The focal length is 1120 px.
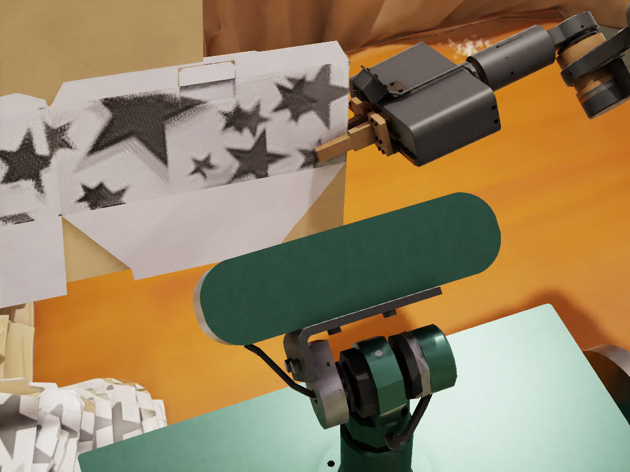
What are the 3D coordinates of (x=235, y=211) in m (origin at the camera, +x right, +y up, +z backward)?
(-0.075, 0.023, -1.051)

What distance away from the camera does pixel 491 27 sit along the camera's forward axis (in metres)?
1.70

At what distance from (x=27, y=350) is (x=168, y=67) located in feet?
1.52

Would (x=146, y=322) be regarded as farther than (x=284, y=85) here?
Yes

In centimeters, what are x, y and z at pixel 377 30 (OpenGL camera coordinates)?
(9.3, 30.8, -167.4)

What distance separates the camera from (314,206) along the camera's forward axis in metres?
1.09

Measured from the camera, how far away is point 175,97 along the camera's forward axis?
96.9 centimetres

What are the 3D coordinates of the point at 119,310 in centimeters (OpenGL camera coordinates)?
(-23.7, -9.0, -136.1)

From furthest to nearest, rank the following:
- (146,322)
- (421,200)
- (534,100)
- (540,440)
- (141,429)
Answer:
(534,100), (421,200), (146,322), (141,429), (540,440)

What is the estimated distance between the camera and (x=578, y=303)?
53.06 inches

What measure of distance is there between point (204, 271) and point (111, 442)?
0.30 m

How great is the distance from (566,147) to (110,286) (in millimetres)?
637

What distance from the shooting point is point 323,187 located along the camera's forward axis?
1.08 m

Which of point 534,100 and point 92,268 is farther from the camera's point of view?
point 534,100

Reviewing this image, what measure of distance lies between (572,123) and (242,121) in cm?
69.2

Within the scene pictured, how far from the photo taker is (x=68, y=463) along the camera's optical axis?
1.10 meters

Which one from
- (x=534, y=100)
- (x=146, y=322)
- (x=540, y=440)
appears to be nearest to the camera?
(x=540, y=440)

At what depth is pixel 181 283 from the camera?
1385mm

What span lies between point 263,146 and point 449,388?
0.40 m

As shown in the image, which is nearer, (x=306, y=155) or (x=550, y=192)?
(x=306, y=155)

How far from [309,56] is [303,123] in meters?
0.07

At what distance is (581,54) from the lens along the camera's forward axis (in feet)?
3.58

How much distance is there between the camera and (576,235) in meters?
1.42
